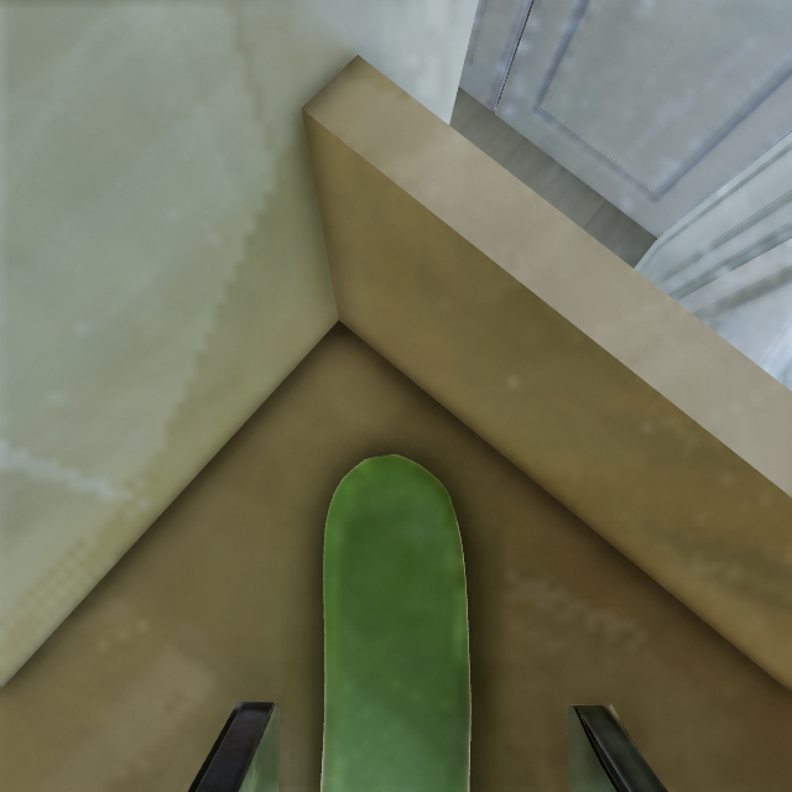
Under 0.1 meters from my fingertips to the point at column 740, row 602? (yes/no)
Yes
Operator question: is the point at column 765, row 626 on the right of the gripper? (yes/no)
Yes
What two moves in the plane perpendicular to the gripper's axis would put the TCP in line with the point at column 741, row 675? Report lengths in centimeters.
Right by 9.2 centimeters and down by 1.2 centimeters
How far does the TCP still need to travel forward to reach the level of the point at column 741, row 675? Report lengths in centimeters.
4.1 centimeters
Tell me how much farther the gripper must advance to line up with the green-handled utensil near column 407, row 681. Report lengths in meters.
0.016 meters
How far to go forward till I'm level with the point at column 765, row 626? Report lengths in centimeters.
1.1 centimeters
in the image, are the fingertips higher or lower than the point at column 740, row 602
Lower
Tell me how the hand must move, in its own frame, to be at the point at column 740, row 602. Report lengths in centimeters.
Right by 6.7 centimeters, up by 2.2 centimeters and forward by 0.9 centimeters
